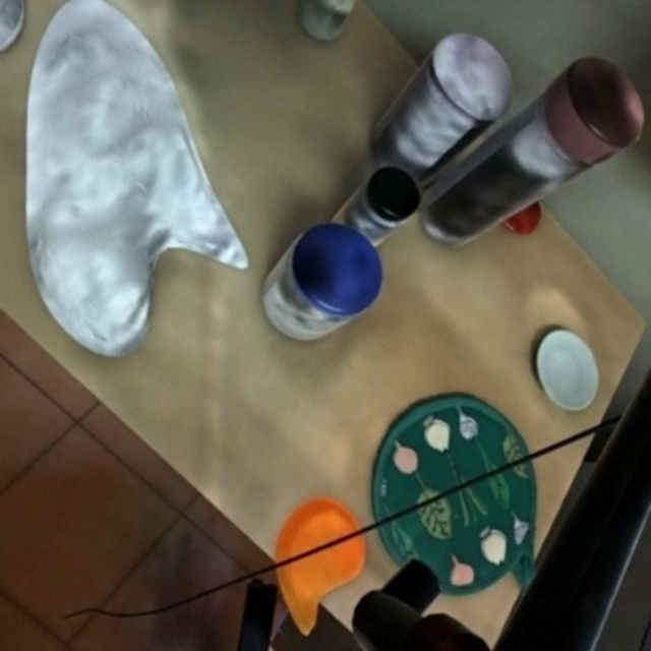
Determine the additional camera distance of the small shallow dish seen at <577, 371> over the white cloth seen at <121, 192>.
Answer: Compared with the white cloth seen at <121, 192>, the small shallow dish seen at <577, 371> is farther from the lens by 15.4 centimetres.
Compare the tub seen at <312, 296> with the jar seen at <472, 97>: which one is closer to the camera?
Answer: Of the two, the tub seen at <312, 296> and the jar seen at <472, 97>, the one nearest the camera is the tub.
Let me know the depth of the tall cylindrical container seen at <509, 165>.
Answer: Relative to the camera, the tall cylindrical container seen at <509, 165> sits at a depth of 38.4 centimetres.
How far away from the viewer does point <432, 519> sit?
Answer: Relative to the camera, point <432, 519> sits at a depth of 42.1 centimetres.
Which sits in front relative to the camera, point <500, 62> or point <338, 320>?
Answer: Comparing how far point <500, 62> and point <338, 320> are from the camera, the nearer is point <338, 320>.
